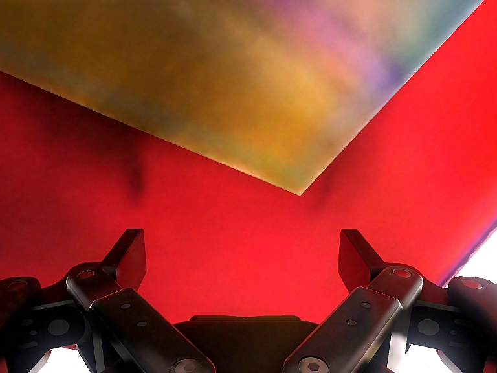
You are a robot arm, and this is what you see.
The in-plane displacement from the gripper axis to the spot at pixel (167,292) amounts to 47 millimeters left and 58 millimeters down.
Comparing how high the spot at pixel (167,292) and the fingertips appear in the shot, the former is lower.
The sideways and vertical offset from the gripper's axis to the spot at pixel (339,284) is 62 millimeters right and 51 millimeters down.
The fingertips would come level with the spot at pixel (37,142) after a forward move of 13 millimeters.
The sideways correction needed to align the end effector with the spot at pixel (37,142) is 98 millimeters left.
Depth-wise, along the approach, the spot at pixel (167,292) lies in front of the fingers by 44 millimeters.
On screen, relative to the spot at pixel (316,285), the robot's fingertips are higher.
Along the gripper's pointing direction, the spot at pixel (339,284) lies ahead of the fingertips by 42 millimeters.
